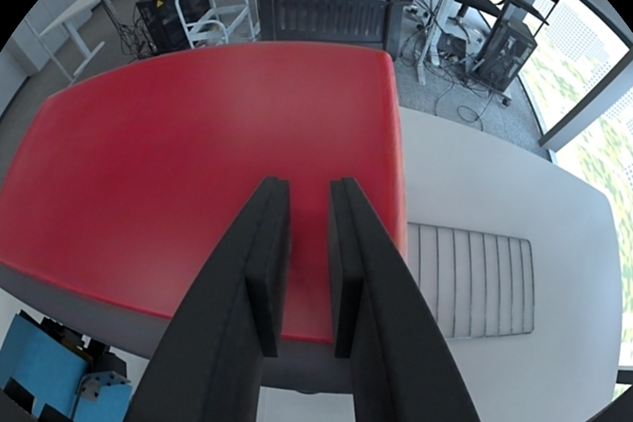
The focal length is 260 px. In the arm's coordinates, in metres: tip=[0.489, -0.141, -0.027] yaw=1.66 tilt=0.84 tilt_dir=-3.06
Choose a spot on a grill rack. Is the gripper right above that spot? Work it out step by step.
Grill rack: pixel (419, 269)
Where the gripper would land: (309, 232)
Gap right in the picture ≈ 0.127 m
Gap up in the picture ≈ 0.020 m (as if seen from straight overhead; perspective puts the point's pixel below the landing spot)
Picture right, in the arm's axes = (cos(yaw), sin(yaw)) = (cos(1.66), sin(1.66)) = (-0.089, 0.996)
Picture up, in the arm's axes = (-sin(yaw), cos(yaw)) = (-0.996, -0.089)
Move = gap right × picture right + gap up × picture up = 0.127 × (-0.089, 0.996) + 0.020 × (-0.996, -0.089) = (-0.031, 0.125) m
Target = tip + move = (0.489, -0.141) + (-0.031, 0.125) = (0.458, -0.016) m
Length of the move = √((-0.031)² + 0.125²) = 0.129 m
Lined up (within 0.02 m)? 0.129 ≥ 0.02, so no
